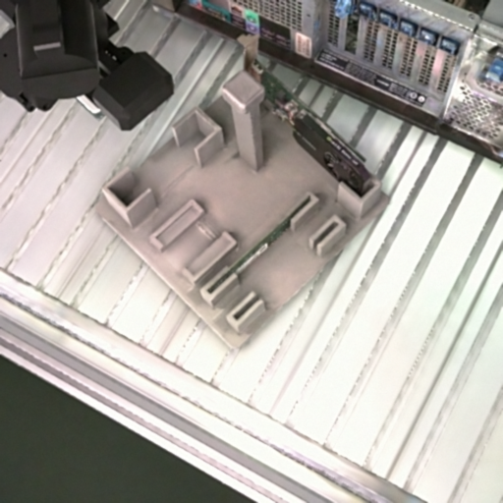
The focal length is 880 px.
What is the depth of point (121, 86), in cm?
73.5
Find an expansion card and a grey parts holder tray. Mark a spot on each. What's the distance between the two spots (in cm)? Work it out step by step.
Expansion card: at (294, 110), depth ≈ 84.4 cm
Grey parts holder tray: at (181, 185), depth ≈ 89.0 cm
Difference across the image ≈ 13.1 cm
Depth difference = 89.0 - 84.4 = 4.6 cm
Distance = √(difference across the image² + depth difference²) = √(13.1² + 4.6²) = 13.9 cm
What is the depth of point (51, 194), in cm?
90.2
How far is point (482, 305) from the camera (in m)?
0.842
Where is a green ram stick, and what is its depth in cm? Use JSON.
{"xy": [235, 267], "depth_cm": 83.3}
